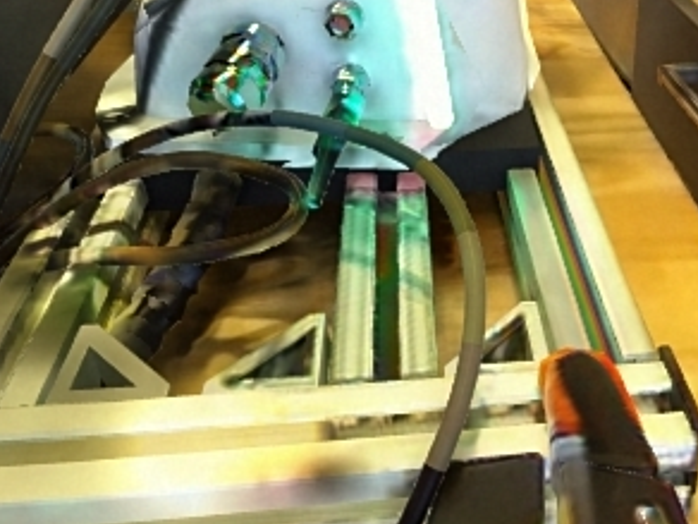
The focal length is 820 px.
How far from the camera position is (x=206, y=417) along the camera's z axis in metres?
0.274

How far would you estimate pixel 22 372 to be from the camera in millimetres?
298

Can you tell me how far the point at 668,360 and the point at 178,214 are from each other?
0.261m

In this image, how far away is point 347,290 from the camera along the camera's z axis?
318 mm

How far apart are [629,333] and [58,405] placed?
0.616 ft

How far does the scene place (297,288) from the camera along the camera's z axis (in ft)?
1.246

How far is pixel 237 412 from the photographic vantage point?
0.901ft

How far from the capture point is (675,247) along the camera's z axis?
1.242 feet

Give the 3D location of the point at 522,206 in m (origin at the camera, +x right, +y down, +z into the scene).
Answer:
(0.077, -0.024, 0.353)

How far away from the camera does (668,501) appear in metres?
0.187

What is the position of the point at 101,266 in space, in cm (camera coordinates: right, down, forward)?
(-9.2, 0.0, 34.3)

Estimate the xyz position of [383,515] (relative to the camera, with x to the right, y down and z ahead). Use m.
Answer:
(0.013, 0.077, 0.266)

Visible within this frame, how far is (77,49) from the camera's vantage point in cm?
34.3

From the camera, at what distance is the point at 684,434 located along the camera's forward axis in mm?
248
